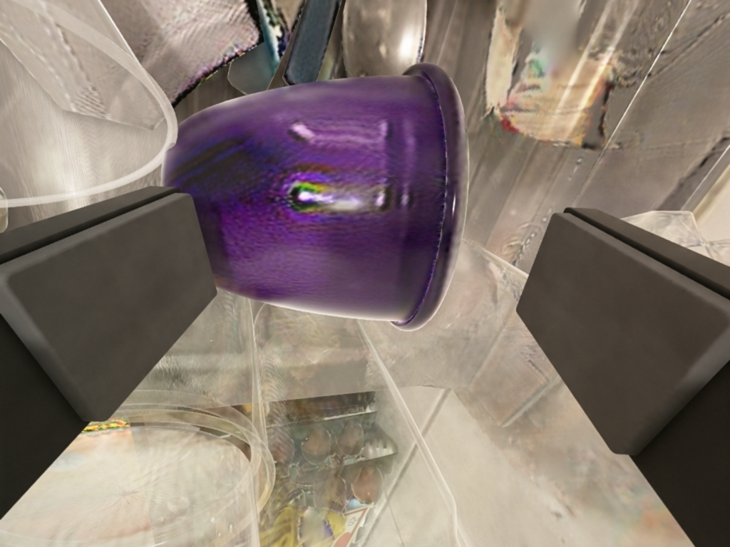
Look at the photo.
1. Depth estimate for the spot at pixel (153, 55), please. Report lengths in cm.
Maybe 8.7 centimetres.
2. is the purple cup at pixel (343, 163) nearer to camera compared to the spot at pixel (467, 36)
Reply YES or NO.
YES
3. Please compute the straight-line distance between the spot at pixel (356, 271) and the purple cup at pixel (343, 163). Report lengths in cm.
Somewhere around 2.8 centimetres.
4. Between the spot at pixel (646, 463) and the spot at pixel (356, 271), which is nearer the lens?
The spot at pixel (646, 463), I think.
